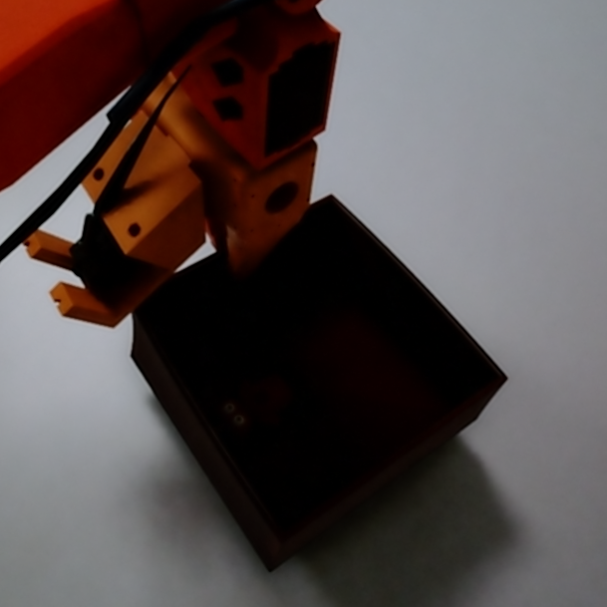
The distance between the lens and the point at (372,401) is 32 cm.
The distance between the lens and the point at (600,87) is 49 cm.
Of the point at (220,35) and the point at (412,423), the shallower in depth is the point at (220,35).
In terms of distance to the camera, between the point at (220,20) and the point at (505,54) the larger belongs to the point at (505,54).
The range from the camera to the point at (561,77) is 49 cm.
